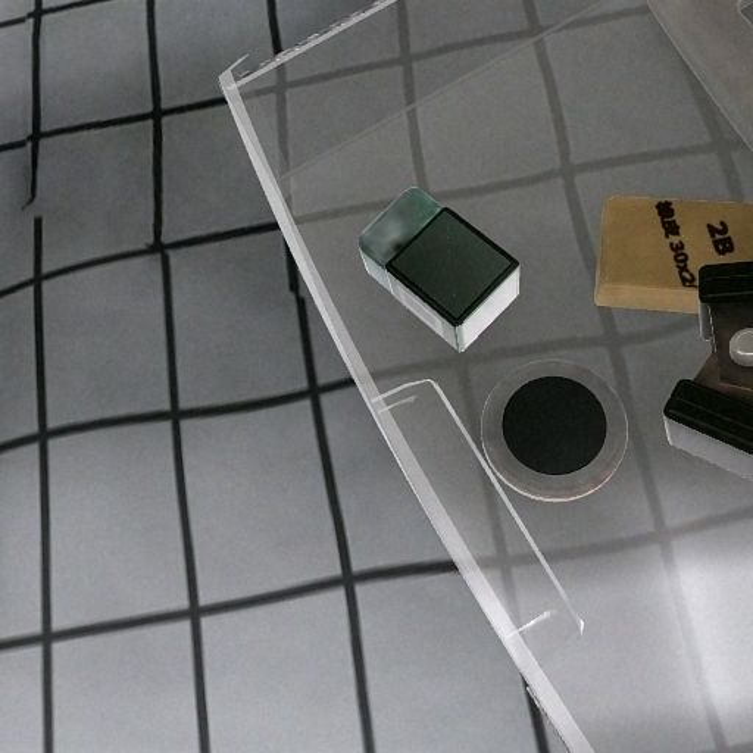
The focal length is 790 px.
how wide the small rectangular block at (416, 258) is in cm? Number only. Answer: 2.3
How long is the small rectangular block at (416, 258), as best you can tell in cm? Number only. Answer: 3.4
At what distance from the camera does the small rectangular block at (416, 258) appear in cm? Number only. Answer: 16.9
